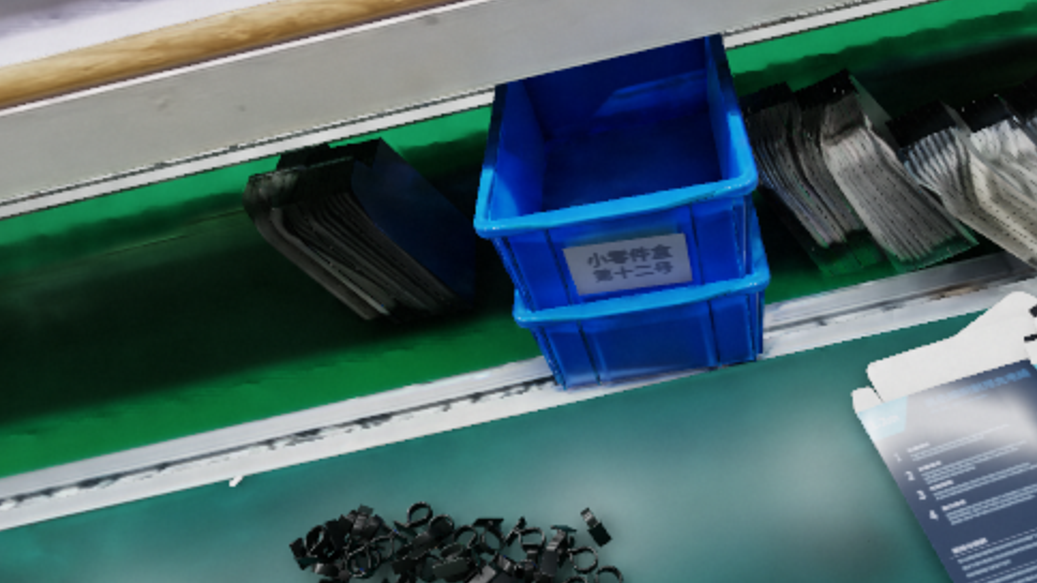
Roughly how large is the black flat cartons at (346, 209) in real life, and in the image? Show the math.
Real span ≈ 15.4 cm
Edge pixels: (285, 152), (455, 312)
Span in pixels = √((455 - 285)² + (312 - 152)²) = 233 px
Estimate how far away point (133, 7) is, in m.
0.364
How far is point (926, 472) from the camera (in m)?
0.390
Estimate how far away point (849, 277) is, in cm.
50.3
